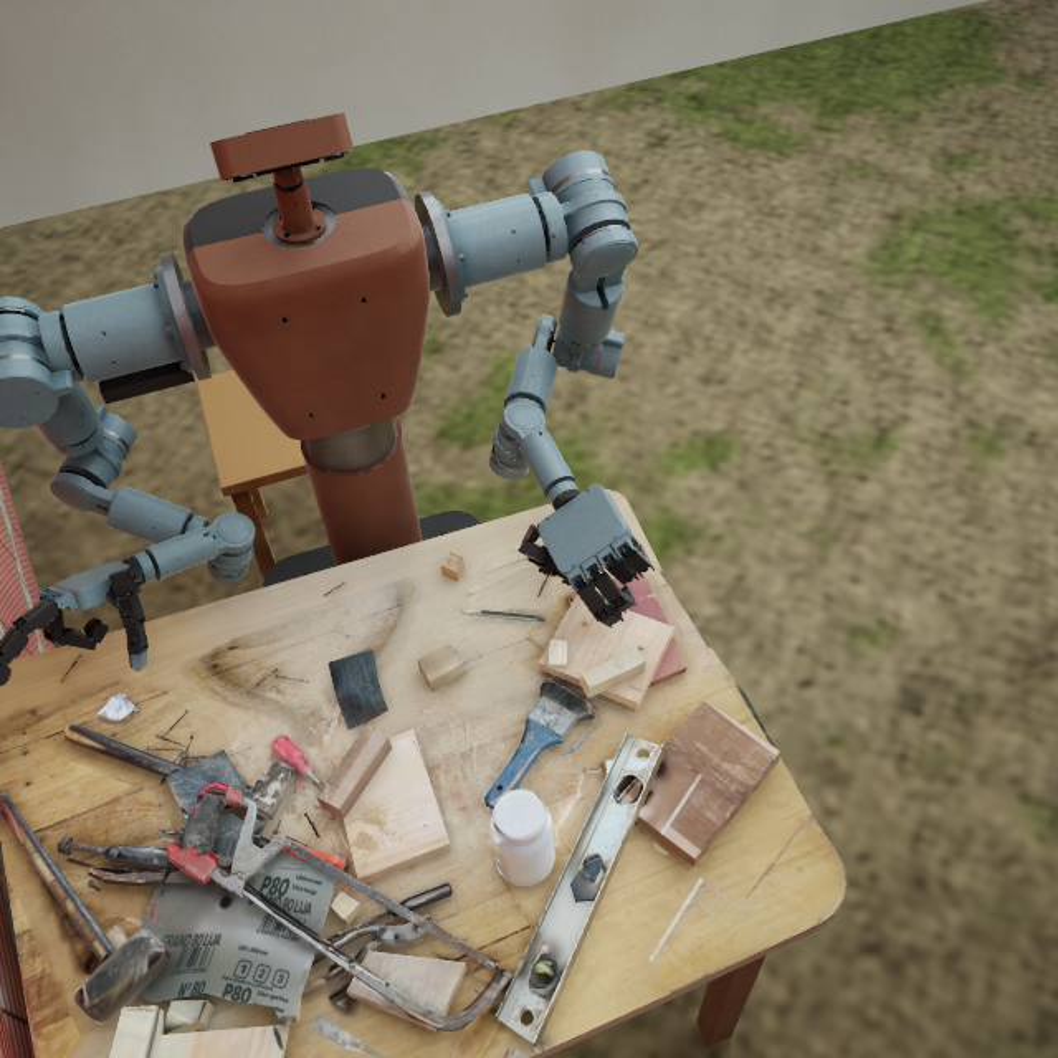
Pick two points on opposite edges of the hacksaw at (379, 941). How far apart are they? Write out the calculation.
Actual size ≈ 44.6 cm
Endpoints: (188, 815), (484, 1011)
Size in the image = √((484 - 188)² + (1011 - 815)²) = 355 px
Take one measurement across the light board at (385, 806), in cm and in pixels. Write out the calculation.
Actual size ≈ 12.0 cm
Endpoints: (343, 820), (432, 791)
Size in the image = √((432 - 343)² + (820 - 791)²) = 94 px
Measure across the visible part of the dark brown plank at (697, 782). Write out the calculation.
Actual size ≈ 19.3 cm
Endpoints: (655, 836), (743, 726)
Size in the image = √((743 - 655)² + (836 - 726)²) = 141 px
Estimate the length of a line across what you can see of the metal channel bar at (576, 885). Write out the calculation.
Actual size ≈ 6.2 cm
Endpoints: (559, 878), (603, 897)
Size in the image = √((603 - 559)² + (897 - 878)²) = 48 px
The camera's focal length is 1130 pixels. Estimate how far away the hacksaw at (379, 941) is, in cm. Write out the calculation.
Depth = focal length · actual size / size in the image = 1130 · 44.6 / 355 = 142.0 cm
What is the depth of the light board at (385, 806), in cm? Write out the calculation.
Depth = focal length · actual size / size in the image = 1130 · 12.0 / 94 = 144.3 cm
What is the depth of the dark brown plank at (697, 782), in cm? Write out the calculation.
Depth = focal length · actual size / size in the image = 1130 · 19.3 / 141 = 154.7 cm
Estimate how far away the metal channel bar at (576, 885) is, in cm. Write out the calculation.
Depth = focal length · actual size / size in the image = 1130 · 6.2 / 48 = 146.0 cm
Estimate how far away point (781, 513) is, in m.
2.71
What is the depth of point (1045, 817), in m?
2.23
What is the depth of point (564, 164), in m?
1.54
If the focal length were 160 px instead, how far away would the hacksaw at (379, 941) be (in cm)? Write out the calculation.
Depth = focal length · actual size / size in the image = 160 · 44.6 / 355 = 20.1 cm
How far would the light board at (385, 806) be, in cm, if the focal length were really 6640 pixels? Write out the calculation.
Depth = focal length · actual size / size in the image = 6640 · 12.0 / 94 = 847.7 cm
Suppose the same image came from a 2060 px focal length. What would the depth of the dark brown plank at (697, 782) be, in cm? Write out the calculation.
Depth = focal length · actual size / size in the image = 2060 · 19.3 / 141 = 282.0 cm
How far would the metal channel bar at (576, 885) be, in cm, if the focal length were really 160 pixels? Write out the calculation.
Depth = focal length · actual size / size in the image = 160 · 6.2 / 48 = 20.7 cm
